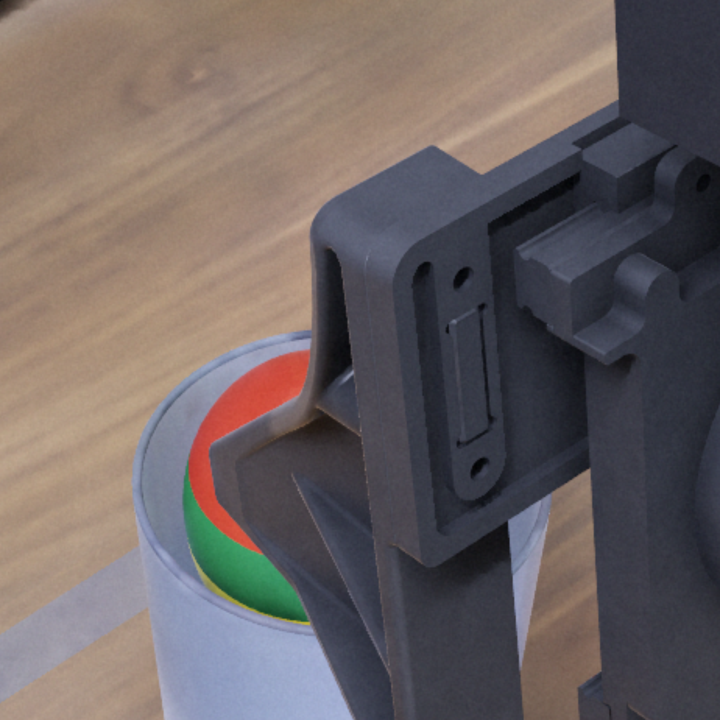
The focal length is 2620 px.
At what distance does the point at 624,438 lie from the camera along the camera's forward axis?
332mm

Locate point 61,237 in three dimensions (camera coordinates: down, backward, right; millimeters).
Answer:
(-40, -866, -99)

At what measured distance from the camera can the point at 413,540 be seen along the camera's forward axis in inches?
13.26

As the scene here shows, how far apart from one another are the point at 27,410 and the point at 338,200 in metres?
0.50

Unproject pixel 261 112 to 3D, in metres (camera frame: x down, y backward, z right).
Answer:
(-0.086, -0.914, -0.035)

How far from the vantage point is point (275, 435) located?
39.5 cm

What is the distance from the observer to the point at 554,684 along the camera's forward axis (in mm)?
734

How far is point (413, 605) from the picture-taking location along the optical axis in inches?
13.84

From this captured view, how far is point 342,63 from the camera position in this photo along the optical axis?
936mm

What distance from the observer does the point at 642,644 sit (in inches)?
13.84

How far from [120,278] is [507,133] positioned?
0.493ft

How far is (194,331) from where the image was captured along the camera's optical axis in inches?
32.86

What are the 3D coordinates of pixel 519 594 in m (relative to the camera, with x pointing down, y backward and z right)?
(0.049, -0.550, 0.033)

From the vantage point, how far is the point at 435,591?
1.160 ft
